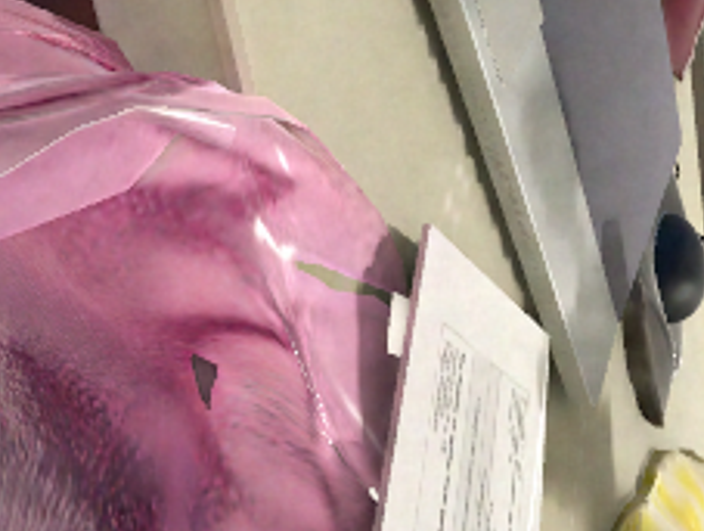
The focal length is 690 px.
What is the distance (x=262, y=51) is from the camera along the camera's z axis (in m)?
0.15

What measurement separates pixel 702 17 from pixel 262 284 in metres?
0.72

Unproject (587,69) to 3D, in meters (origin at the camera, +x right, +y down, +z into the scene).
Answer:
(0.099, -0.080, 0.297)

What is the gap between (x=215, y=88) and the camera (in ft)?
0.42

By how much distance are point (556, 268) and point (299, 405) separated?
0.14m

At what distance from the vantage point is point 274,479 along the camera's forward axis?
163 mm

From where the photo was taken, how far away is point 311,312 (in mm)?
154

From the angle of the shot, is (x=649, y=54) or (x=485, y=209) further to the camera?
(x=649, y=54)

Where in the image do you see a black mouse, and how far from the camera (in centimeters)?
(671,274), 46.3 centimeters

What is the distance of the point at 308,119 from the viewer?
16.1cm

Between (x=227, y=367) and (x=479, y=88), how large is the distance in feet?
0.39

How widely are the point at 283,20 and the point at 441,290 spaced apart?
0.07 metres

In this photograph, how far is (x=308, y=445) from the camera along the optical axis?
0.511 ft

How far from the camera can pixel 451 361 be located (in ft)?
0.60

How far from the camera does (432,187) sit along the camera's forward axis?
21.2cm

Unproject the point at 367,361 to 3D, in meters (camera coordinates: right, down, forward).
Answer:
(0.004, 0.024, 0.168)
